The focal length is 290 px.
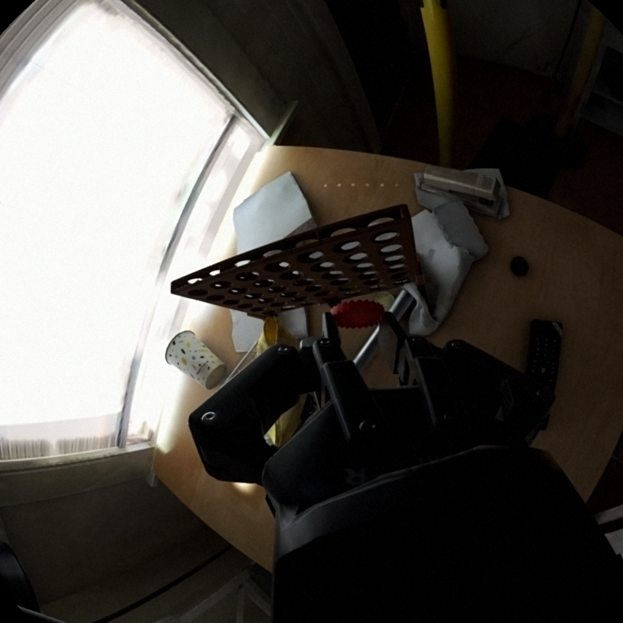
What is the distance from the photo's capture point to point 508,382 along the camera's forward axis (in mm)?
91

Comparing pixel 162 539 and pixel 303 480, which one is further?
pixel 162 539

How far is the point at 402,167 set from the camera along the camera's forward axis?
0.466m

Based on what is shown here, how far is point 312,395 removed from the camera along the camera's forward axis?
0.434m

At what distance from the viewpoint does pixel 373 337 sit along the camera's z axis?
41.9cm

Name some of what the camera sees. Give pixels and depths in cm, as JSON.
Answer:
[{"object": "gray sponge", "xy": [448, 221], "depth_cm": 40.4}, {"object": "chair", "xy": [263, 578], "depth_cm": 70.6}, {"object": "post", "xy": [558, 137], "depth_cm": 84.9}, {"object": "red disc", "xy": [370, 312], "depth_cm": 16.0}, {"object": "brown game rack", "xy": [261, 262], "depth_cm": 25.3}, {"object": "metal stapler", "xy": [442, 183], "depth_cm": 39.9}]

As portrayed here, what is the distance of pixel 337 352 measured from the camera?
11.7 centimetres

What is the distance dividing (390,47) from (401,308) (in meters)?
1.583

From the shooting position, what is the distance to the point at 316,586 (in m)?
0.029

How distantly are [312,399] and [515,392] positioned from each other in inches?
14.49

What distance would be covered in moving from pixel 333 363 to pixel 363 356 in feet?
1.066

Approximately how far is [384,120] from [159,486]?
190.6 cm

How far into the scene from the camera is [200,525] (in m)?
1.046

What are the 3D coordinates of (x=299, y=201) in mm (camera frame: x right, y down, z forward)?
(-23, -205, 510)

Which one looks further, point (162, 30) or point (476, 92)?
point (476, 92)

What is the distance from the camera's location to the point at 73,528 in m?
0.433

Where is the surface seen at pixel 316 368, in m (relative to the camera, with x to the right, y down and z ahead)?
(0.002, 0.025, 0.122)

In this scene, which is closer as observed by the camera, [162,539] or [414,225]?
[414,225]
